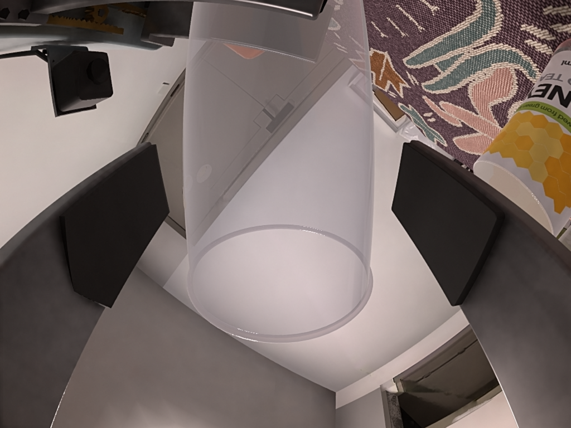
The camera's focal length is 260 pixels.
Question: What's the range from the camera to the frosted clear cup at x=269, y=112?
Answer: 5.6 cm

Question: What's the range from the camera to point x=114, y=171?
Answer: 6.1 cm

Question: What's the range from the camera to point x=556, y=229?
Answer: 6.9 cm

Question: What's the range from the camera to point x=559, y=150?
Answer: 6.3 cm

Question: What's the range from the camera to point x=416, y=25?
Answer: 19.8 cm

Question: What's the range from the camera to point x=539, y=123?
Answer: 7.1 cm

